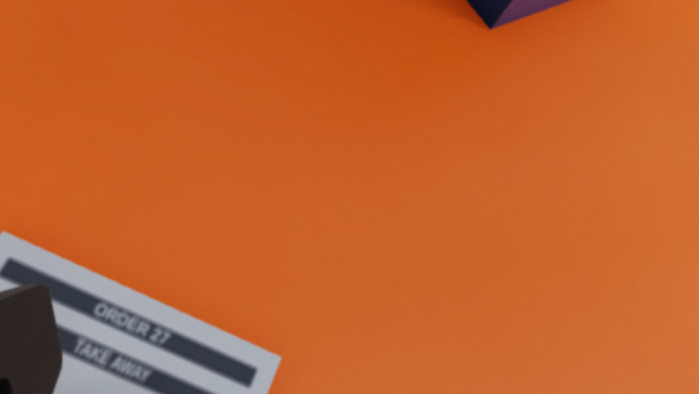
deeper of the spot at (61,335) and the spot at (10,335) ... the spot at (61,335)
the spot at (145,333) to the spot at (61,335) straight line ... 2.0 cm
lens-to-spot at (187,315) distance ... 20.5 cm
the spot at (25,273) distance to camera ... 19.3 cm
